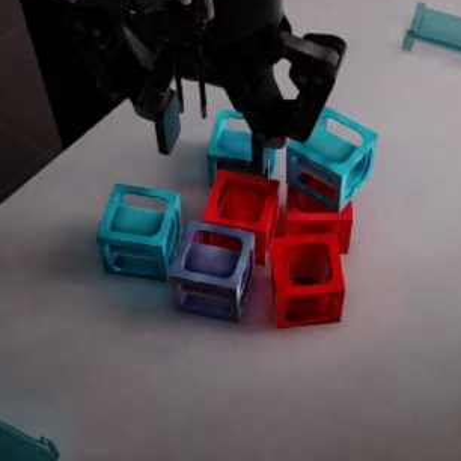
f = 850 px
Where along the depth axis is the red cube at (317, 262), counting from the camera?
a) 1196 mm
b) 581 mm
b) 581 mm
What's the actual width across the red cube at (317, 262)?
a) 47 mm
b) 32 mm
a) 47 mm
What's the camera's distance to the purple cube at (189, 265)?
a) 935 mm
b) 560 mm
b) 560 mm
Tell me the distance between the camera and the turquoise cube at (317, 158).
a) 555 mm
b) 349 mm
a) 555 mm
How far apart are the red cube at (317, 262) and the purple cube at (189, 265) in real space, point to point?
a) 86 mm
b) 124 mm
a) 86 mm
